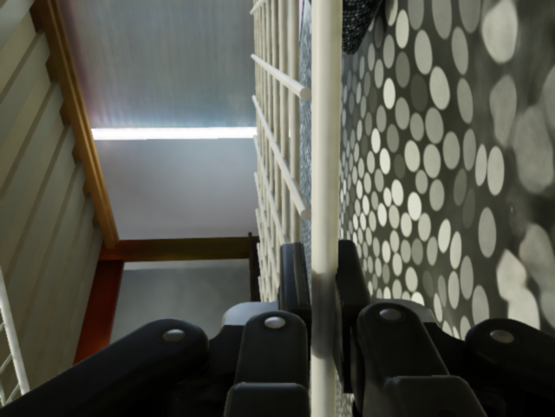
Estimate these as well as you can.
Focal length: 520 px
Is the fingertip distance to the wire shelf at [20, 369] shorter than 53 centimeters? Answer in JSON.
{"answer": true}

